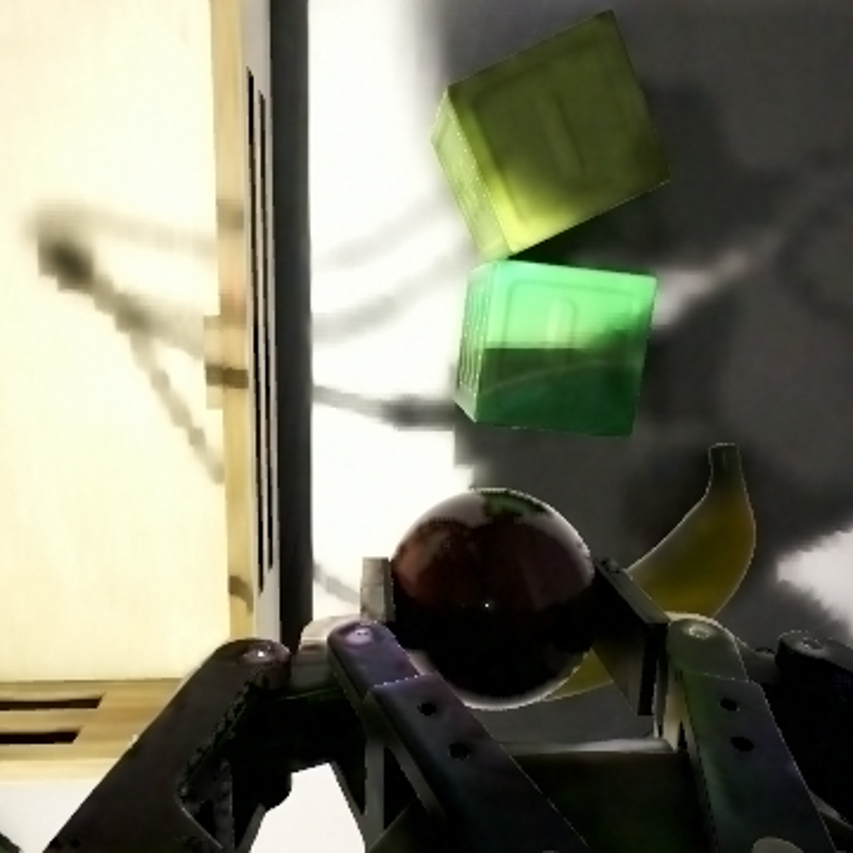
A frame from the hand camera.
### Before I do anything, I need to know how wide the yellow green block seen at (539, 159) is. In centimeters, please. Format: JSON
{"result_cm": 6.8}

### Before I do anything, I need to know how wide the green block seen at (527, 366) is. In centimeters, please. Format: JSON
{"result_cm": 6.6}

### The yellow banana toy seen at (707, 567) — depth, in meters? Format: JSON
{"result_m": 0.241}

